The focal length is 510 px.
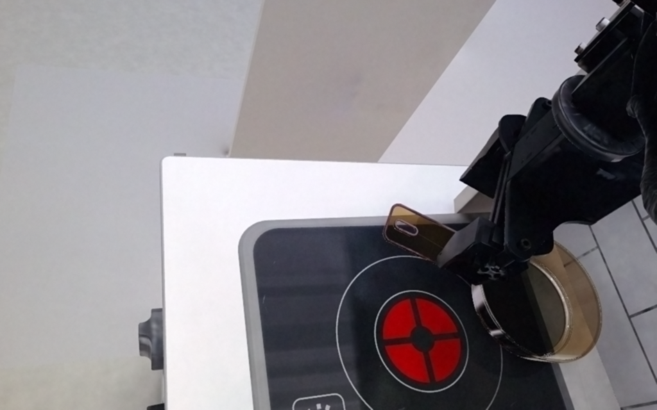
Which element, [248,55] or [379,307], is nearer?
[379,307]

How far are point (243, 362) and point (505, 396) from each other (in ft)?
0.514

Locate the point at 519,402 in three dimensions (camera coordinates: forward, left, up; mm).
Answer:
(307, -114, -118)

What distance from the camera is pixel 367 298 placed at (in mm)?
311

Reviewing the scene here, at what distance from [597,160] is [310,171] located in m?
0.187

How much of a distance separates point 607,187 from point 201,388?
0.215 m

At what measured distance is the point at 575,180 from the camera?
0.223 m

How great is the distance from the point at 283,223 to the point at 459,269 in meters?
0.110

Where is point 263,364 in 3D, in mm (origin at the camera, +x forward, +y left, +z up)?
(274, 35, -85)

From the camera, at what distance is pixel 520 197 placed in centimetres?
23.5

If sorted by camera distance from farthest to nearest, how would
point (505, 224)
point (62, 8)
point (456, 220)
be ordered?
point (62, 8) > point (456, 220) > point (505, 224)

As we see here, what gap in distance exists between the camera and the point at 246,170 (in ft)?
1.102

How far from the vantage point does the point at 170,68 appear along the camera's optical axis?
4.010ft

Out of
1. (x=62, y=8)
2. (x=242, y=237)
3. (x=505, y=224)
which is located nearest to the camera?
(x=505, y=224)

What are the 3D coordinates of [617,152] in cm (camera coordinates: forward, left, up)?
(19.8, -11.2, 2.0)

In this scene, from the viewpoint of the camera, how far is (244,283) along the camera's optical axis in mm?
294

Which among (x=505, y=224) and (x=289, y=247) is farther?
(x=289, y=247)

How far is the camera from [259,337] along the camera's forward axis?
0.281m

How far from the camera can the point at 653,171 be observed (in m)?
0.116

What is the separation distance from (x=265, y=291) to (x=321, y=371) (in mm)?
54

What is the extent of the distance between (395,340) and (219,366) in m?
0.102

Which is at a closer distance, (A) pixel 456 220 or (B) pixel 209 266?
(B) pixel 209 266

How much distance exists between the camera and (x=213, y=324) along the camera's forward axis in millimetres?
282
